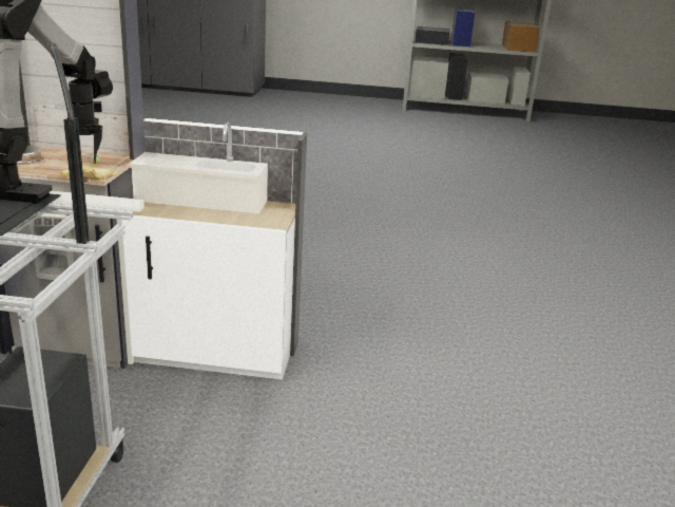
Is the separation between the white cupboard at pixel (x=234, y=300) and the camera under 1 meter? Answer yes or no.
no
Which lies at a shorter distance from the camera: the spot at (x=325, y=194) or the spot at (x=382, y=429)?
spot at (x=382, y=429)
I need to know: is the spot at (x=553, y=437) over 3 meters from the camera? Answer yes or no.
no
From the spot at (x=415, y=279), how far is the spot at (x=64, y=228)? I need it in metres. Digits only.
1.50
depth from camera for the spot at (x=492, y=233)
I need it in metres. Digits only.
3.22
